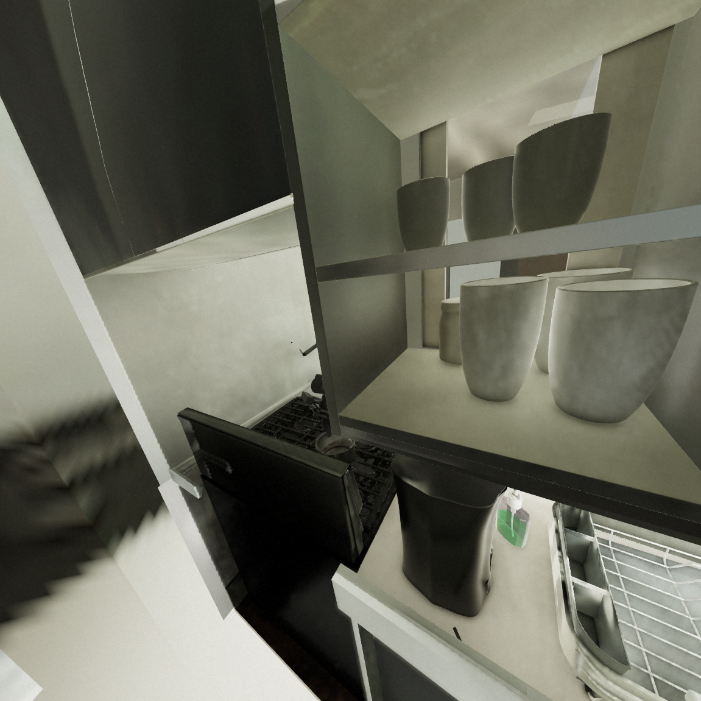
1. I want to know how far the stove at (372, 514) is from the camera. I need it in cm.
69.5
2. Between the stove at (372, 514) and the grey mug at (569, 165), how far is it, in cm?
81.3
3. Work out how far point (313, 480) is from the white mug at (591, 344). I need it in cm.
56.6
